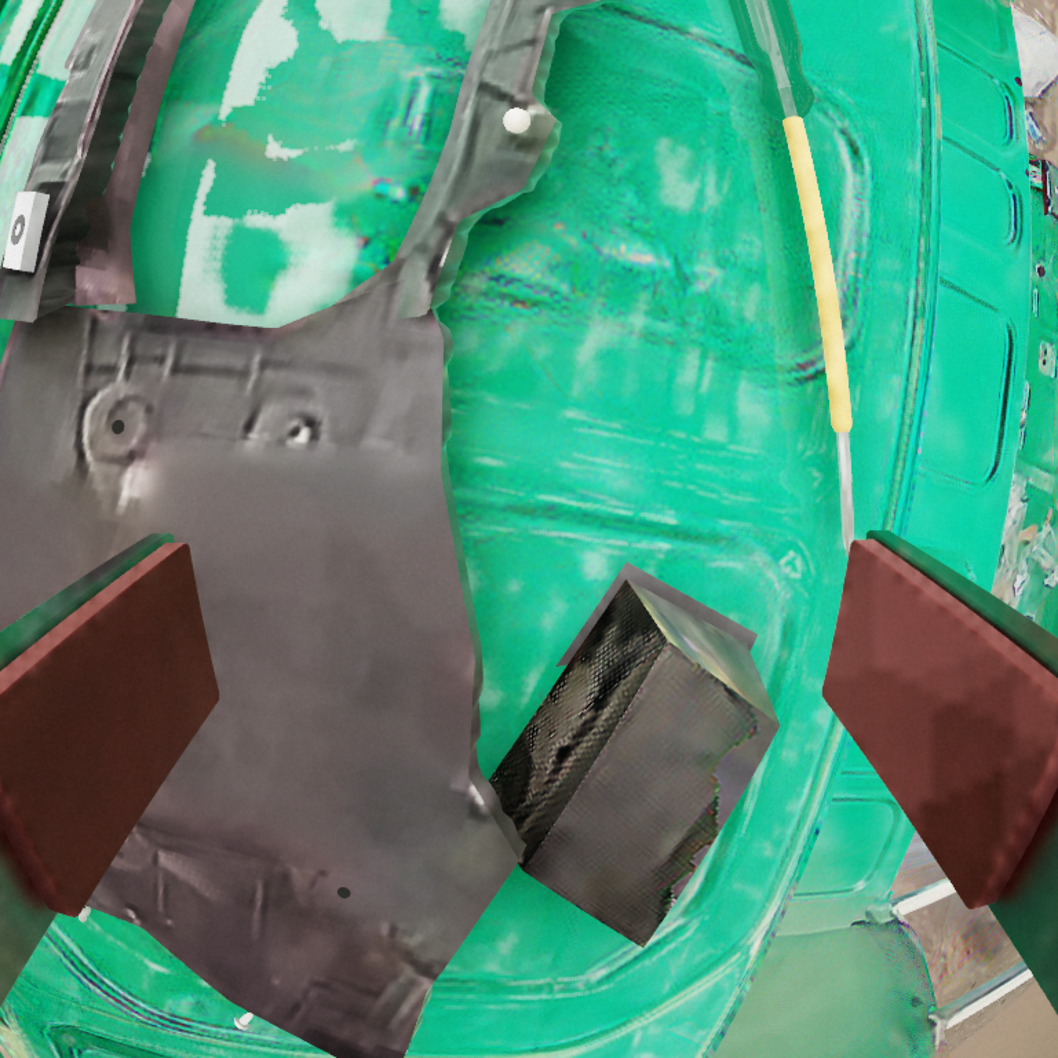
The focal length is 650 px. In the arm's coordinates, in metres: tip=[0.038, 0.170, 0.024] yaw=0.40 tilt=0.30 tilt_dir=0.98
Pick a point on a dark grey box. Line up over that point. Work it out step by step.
Dark grey box: pixel (642, 670)
Where the gripper would land: (441, 539)
Offset right in the picture ≈ 0.047 m
Offset up in the picture ≈ -0.034 m
Picture right, in the arm's axes = (cos(yaw), sin(yaw)) = (cos(0.40), sin(0.40)) = (0.921, 0.389)
Picture up, in the arm's axes = (-sin(yaw), cos(yaw)) = (-0.389, 0.921)
Move = offset right * picture right + offset up * picture up = 0.047 * (0.921, 0.389) + (-0.034) * (-0.389, 0.921) = (0.057, -0.013) m
New position = tip + move = (0.038, 0.170) + (0.057, -0.013) = (0.095, 0.157) m
Distance to move = sqrt(0.057^2 + (-0.013)^2) = 0.058 m
Already lined up (within 0.02 m)? 0.058 >= 0.02, so no
